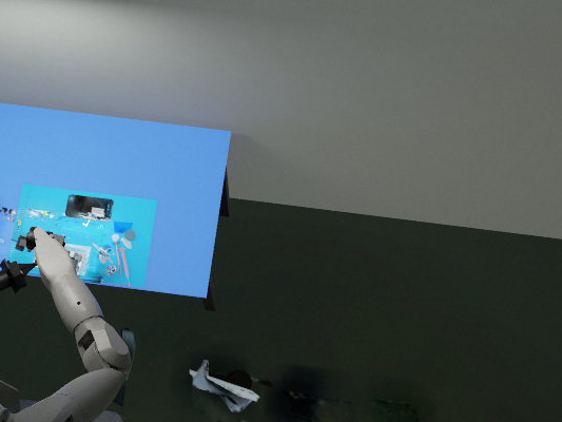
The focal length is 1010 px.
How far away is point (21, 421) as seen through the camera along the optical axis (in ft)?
7.484

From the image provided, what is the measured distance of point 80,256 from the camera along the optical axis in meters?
3.113

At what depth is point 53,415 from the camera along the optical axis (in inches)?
91.55

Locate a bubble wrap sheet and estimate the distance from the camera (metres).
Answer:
[79, 248], 3.129 metres

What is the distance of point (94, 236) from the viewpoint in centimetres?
314.4

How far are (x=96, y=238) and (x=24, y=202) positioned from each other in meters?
0.260

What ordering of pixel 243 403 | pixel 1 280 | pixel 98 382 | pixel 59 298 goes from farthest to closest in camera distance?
pixel 243 403 > pixel 1 280 > pixel 59 298 > pixel 98 382

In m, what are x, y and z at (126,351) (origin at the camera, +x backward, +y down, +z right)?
(-2.684, 0.374, -0.412)

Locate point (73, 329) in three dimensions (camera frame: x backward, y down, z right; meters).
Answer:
(-2.727, 0.321, -0.562)

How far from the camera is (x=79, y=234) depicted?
3145 millimetres

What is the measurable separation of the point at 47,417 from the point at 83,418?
5.06 inches

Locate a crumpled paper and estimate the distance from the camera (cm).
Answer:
(234, 407), 355.2 cm

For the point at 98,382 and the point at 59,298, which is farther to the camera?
the point at 59,298

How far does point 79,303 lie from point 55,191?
1.842 ft

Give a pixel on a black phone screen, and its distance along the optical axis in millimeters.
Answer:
(102, 209), 3167 millimeters

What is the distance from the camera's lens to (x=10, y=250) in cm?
312.3

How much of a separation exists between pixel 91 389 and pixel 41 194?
0.898 m

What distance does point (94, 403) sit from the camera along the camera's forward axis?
8.106 feet

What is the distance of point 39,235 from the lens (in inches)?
112.25

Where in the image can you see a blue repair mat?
(33, 199)

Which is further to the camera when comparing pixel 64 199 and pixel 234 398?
pixel 234 398
